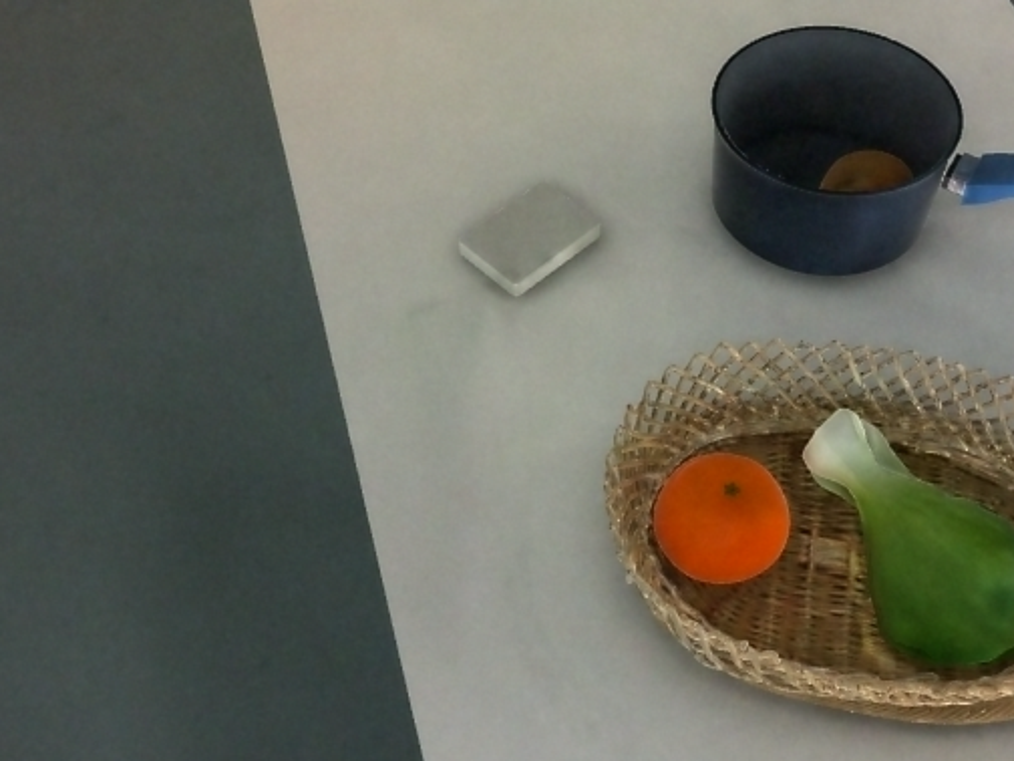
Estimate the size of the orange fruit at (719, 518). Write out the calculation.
Actual size ≈ 7.6 cm
Edges: (654, 518), (788, 518)
Size in the image = 788 - 654 = 134 px
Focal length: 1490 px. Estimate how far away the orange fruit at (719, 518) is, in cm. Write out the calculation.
Distance = focal length * actual size / size in the image = 1490 * 7.6 / 134 = 84.5 cm
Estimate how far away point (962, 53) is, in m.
1.19
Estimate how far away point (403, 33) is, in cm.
117.5
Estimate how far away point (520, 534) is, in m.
0.91
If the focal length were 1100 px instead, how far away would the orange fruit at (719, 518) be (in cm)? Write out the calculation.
Distance = focal length * actual size / size in the image = 1100 * 7.6 / 134 = 62.4 cm
